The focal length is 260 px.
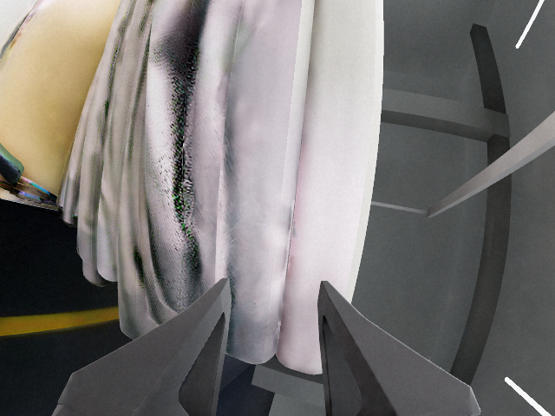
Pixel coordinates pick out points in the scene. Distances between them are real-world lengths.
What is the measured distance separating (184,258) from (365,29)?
16.2 centimetres

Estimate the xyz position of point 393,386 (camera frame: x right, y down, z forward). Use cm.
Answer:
(2.3, 3.5, 3.9)

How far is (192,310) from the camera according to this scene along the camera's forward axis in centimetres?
7.2

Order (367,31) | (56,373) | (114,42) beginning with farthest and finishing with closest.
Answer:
1. (56,373)
2. (114,42)
3. (367,31)

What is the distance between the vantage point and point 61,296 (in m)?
0.77

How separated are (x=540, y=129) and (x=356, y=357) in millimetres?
1040

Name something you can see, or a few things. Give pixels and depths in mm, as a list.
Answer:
- pale grey rectangular slab [340,165]: 112 mm

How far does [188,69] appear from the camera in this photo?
127 mm

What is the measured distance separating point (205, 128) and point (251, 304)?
98 millimetres

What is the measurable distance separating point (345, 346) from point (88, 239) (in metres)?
0.24

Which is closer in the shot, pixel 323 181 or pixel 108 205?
pixel 323 181

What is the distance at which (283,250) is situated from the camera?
12.8 centimetres

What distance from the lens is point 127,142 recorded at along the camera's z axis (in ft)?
0.54

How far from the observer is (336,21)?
0.10 meters

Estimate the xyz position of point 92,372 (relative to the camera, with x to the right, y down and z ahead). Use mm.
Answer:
(-38, 34, 37)

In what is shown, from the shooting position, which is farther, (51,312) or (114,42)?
(51,312)

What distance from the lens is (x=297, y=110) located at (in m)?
0.11

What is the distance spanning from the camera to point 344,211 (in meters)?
0.12
